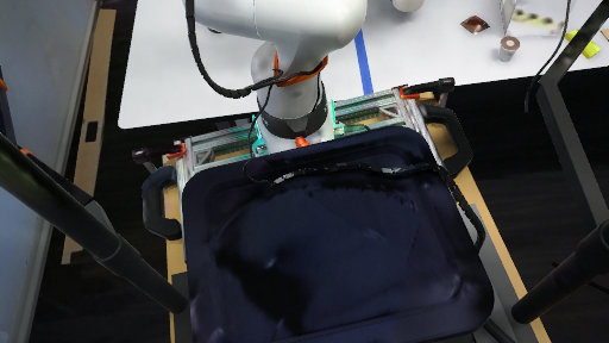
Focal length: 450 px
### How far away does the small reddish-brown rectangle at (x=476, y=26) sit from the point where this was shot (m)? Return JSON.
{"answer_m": 1.113}

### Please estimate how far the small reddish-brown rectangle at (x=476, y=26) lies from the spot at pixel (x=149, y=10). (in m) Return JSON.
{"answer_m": 0.904}

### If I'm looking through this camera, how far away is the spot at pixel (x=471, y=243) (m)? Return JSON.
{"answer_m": 0.584}

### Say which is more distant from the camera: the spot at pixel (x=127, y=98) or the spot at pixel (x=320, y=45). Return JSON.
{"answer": "spot at pixel (x=127, y=98)"}

